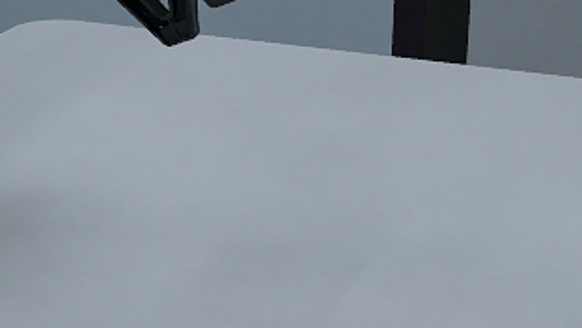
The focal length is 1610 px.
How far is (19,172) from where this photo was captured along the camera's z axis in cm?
103.3

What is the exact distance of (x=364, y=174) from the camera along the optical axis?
3.428 feet

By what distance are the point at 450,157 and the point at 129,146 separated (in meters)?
0.216

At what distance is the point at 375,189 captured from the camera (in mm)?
1019

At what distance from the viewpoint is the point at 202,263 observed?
2.948 ft

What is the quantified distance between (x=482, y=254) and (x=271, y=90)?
338mm

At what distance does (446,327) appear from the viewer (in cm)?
82.8

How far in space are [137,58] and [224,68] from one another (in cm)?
7.4

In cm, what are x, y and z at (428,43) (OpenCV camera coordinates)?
(15.2, -13.4, 179.5)

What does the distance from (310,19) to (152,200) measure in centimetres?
81.3

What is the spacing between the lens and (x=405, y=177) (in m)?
1.040

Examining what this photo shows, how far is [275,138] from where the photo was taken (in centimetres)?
110.9

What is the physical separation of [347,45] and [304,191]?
77.4 cm

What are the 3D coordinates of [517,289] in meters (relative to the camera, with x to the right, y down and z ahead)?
(0.123, 0.068, 0.875)

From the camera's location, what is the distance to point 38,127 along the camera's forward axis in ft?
3.673

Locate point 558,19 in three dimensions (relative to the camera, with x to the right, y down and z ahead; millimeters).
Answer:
(278, -150, 1683)

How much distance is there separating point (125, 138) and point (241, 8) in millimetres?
718

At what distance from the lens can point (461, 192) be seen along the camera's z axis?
1.016 metres
